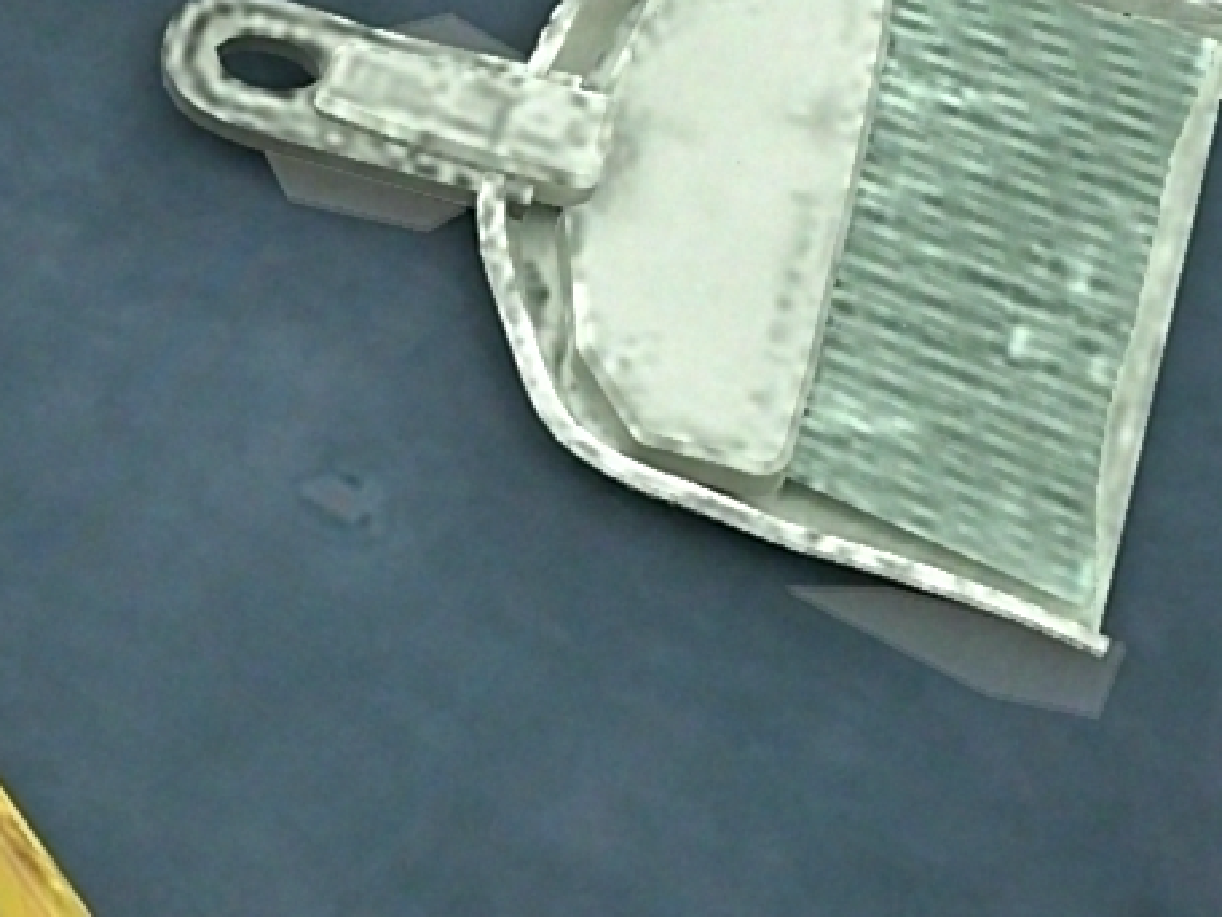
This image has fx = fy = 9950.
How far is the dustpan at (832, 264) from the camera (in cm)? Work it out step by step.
True size ≈ 17.6 cm
Opposite edges: (268, 160), (1168, 327)
Apparent size = sqrt((1168 - 268)^2 + (327 - 160)^2) = 915 px
Depth = focal length * true size / apparent size = 9950 * 17.6 / 915 = 191.4 cm
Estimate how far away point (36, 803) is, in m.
1.859
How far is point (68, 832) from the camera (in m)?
1.857
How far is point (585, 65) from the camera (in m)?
1.927
